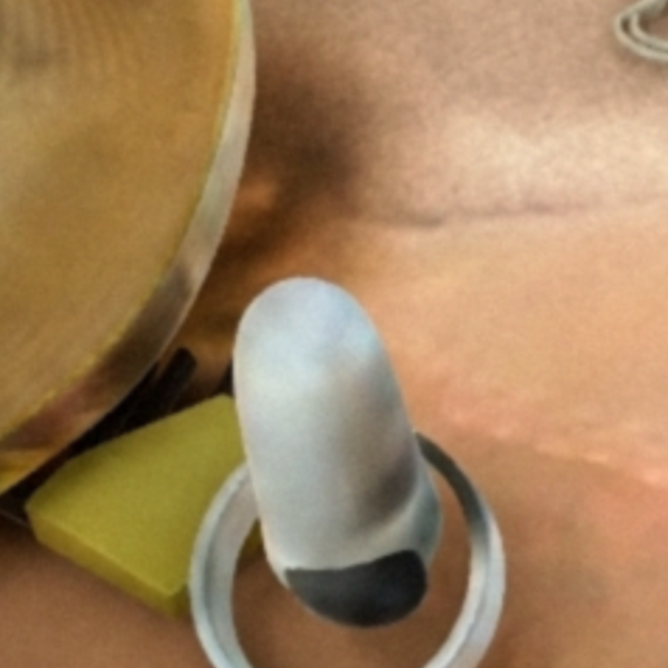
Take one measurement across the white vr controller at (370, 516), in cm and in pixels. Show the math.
True span ≈ 6.8 cm
Endpoints: (222, 486), (502, 543)
Apparent span = √((502 - 222)² + (543 - 486)²) = 286 px
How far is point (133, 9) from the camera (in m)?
0.677
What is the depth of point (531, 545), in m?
0.599
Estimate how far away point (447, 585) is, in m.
0.592
